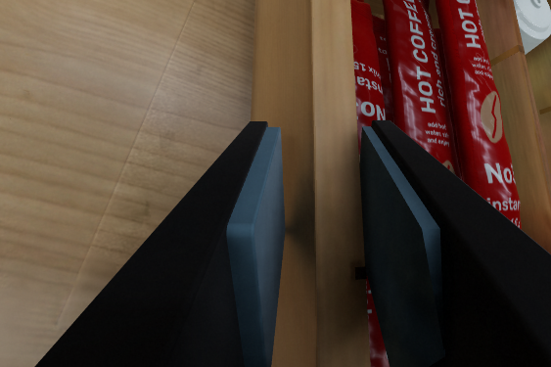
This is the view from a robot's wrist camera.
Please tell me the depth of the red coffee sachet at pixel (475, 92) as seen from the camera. 0.095 meters.
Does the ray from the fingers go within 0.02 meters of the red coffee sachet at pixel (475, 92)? No.
